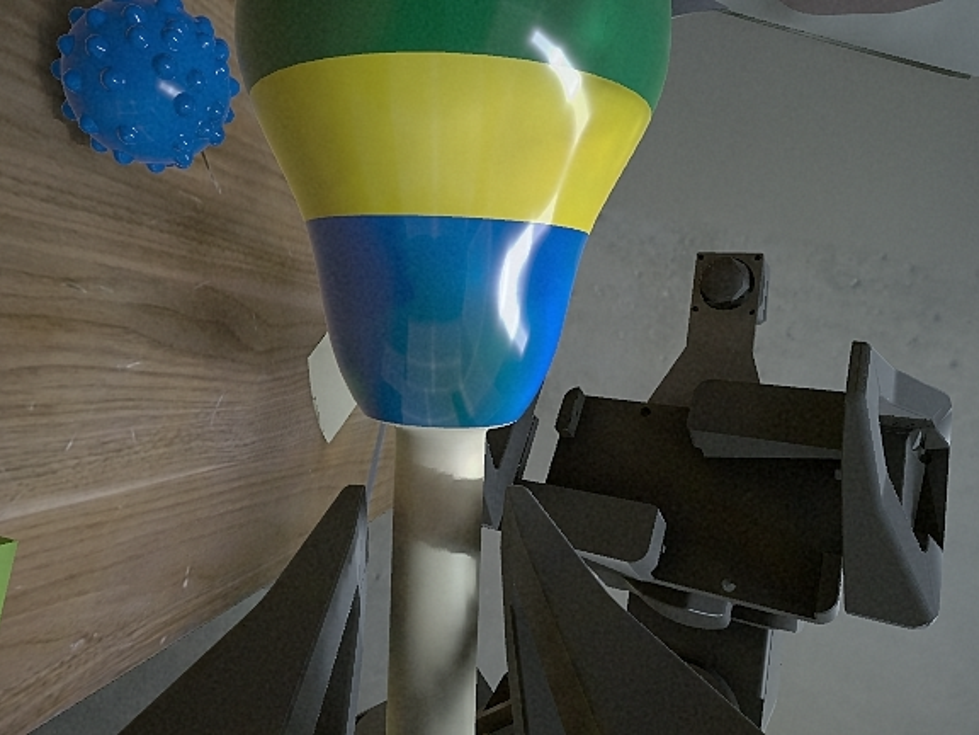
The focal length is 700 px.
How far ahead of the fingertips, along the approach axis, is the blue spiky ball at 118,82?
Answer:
6.5 in
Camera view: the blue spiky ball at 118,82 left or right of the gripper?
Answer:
left
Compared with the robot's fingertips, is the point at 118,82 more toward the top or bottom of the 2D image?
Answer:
top
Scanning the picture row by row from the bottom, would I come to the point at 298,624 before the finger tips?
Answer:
yes
